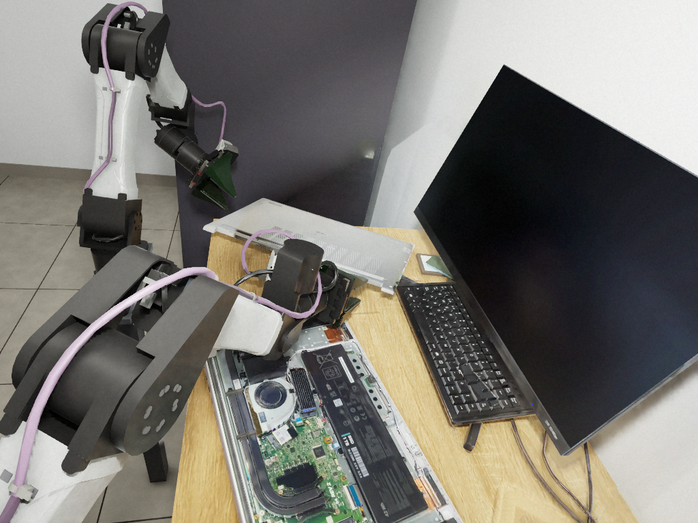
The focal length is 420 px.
The distance between the camera and the black ribbed ssd heatsink @ [306, 404] comes out to 0.593 m.
The direct distance between the black laptop battery @ [387, 481] and the black ribbed ssd heatsink @ [306, 404] works out to 0.148 m.
The picture puts the black monitor @ [600, 217] at a depth of 0.519 m.
Straight-line distance, the black monitor @ [600, 217] to the spot at [127, 114]: 0.694 m.
A straight line from the spot at [420, 446] to the spot at [159, 235] would be 1.829 m long.
Of the black laptop battery @ [387, 481] and the spot at [534, 151], the one with the larger depth is the spot at [534, 151].
The range from the camera to the spot at [159, 235] is 2.052 m.
From the lens, the spot at [503, 185] is about 0.679 m away.
